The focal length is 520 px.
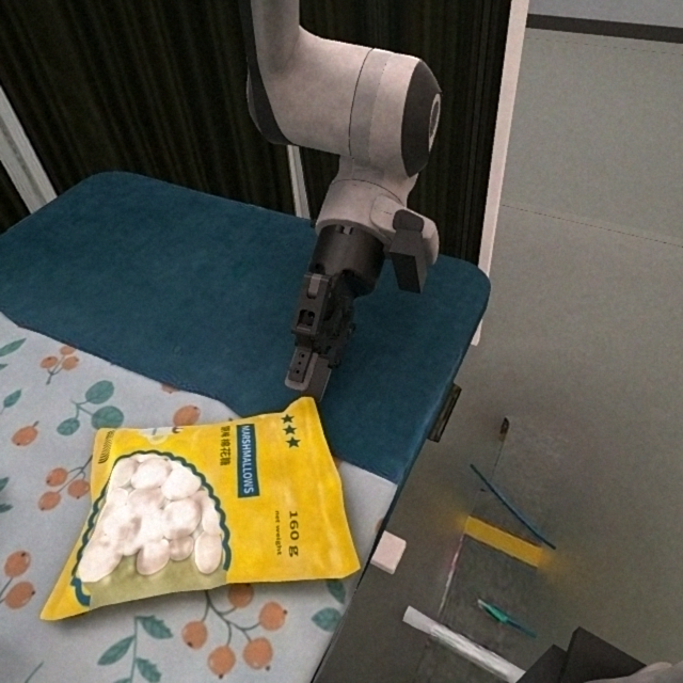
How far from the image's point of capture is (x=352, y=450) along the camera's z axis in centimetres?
50.9

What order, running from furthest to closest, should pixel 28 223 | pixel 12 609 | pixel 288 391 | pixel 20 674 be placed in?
1. pixel 28 223
2. pixel 288 391
3. pixel 12 609
4. pixel 20 674

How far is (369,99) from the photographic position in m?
0.448

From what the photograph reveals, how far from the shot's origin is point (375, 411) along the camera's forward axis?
54.0 cm

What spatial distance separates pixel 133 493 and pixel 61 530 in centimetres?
9.8

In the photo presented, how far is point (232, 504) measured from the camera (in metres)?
0.428

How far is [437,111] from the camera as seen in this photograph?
1.606ft

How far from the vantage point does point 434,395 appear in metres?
0.550

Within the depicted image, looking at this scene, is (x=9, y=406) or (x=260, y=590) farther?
(x=9, y=406)

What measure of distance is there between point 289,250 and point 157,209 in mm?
252

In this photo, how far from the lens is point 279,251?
2.413 ft

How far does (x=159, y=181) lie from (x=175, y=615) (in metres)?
0.705

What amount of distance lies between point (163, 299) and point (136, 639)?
40.4 centimetres

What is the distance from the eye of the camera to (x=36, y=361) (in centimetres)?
61.3

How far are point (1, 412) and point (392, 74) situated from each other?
1.734 ft

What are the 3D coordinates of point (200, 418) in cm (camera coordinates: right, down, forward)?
(-14.9, 8.1, 54.4)

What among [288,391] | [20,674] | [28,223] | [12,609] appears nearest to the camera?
[20,674]

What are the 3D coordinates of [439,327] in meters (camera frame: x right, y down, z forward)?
(0.117, -0.017, 0.618)

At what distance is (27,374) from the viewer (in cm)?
60.0

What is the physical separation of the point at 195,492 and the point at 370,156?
0.340 m

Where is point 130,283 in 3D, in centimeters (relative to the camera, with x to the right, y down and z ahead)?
(-28.7, -7.9, 70.4)

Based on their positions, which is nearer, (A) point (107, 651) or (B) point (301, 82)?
(A) point (107, 651)

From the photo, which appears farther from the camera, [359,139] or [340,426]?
[340,426]
